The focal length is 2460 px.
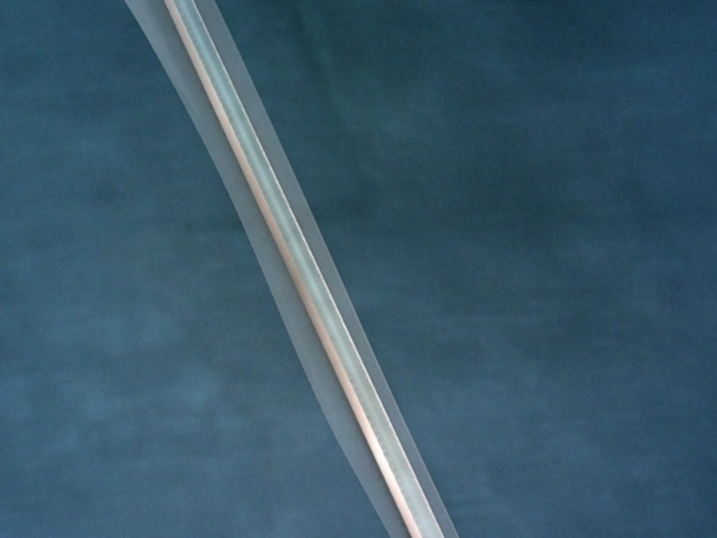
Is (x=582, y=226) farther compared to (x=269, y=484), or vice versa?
(x=582, y=226)

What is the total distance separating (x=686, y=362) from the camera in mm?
514

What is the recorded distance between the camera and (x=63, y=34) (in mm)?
517

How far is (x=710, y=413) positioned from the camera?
1.670ft

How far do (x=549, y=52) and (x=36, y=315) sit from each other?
0.135 metres

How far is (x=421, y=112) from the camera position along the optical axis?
1.736ft

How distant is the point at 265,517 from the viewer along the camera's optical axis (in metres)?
0.473

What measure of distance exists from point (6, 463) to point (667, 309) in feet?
0.475

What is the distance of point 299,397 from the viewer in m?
0.488

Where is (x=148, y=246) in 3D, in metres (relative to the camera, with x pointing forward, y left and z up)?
(0.497, 0.042, 0.005)

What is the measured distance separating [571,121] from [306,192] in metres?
0.065

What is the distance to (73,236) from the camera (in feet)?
1.620

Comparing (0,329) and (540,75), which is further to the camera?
(540,75)

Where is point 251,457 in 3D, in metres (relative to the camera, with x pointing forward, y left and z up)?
(0.479, 0.021, -0.037)

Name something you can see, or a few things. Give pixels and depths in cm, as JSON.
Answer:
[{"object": "plastic wrapped straw", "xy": [188, 31], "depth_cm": 51.8}]

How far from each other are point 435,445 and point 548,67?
99 mm

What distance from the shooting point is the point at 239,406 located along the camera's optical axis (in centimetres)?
48.4

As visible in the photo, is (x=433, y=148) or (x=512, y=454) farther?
(x=433, y=148)
